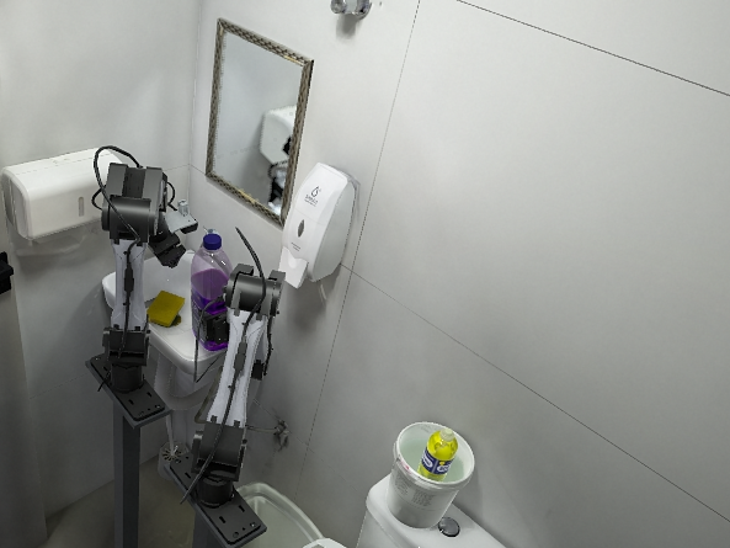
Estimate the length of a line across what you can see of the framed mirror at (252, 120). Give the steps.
Real size ≈ 39.9 cm
Edges: (239, 199), (266, 37)
Size in the image = √((266 − 239)² + (199 − 37)²) = 164 px
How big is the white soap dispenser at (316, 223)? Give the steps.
Real size ≈ 20.4 cm
Edges: (307, 261), (332, 167)
Size in the image = √((332 − 307)² + (261 − 167)²) = 97 px
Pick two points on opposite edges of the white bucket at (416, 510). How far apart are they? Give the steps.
Real size ≈ 13.9 cm
Edges: (394, 460), (457, 491)
Size in the image = √((457 − 394)² + (491 − 460)²) = 70 px
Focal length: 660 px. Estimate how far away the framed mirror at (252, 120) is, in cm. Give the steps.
Depth = focal length × real size / size in the image = 660 × 39.9 / 164 = 160.6 cm
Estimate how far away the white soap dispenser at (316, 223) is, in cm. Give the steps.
Depth = focal length × real size / size in the image = 660 × 20.4 / 97 = 138.8 cm
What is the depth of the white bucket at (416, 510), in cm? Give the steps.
Depth = focal length × real size / size in the image = 660 × 13.9 / 70 = 131.1 cm
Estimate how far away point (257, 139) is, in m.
1.557
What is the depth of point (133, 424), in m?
1.282
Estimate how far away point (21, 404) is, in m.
1.705
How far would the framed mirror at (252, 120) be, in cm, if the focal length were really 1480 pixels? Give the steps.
Depth = focal length × real size / size in the image = 1480 × 39.9 / 164 = 360.1 cm
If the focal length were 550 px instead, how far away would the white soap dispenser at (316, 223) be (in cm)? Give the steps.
Depth = focal length × real size / size in the image = 550 × 20.4 / 97 = 115.7 cm
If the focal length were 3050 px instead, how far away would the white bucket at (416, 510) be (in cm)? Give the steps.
Depth = focal length × real size / size in the image = 3050 × 13.9 / 70 = 605.6 cm
